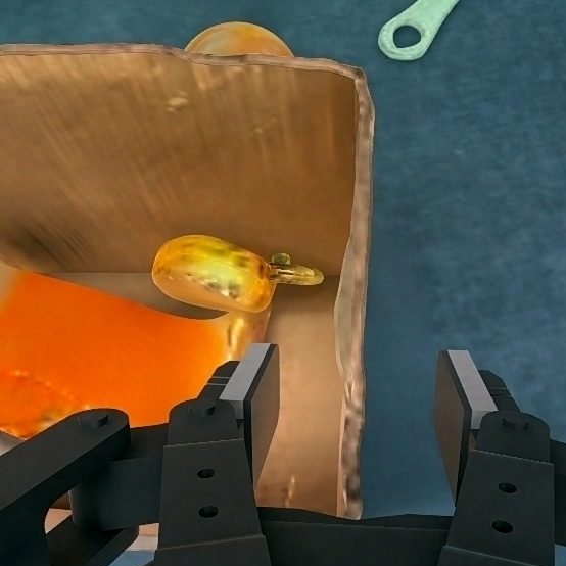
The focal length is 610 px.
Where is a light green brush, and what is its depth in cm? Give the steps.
Location: (425, 20)
Edges: (400, 14), (434, 35)
Span in pixels = √((434 − 400)² + (35 − 14)²) = 40 px
Real span ≈ 2.5 cm
Depth = focal length × real span / span in pixels = 610 × 2.5 / 40 = 38.1 cm
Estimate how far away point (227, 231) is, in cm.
27.5
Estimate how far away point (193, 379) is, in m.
0.279
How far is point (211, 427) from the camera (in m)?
0.108
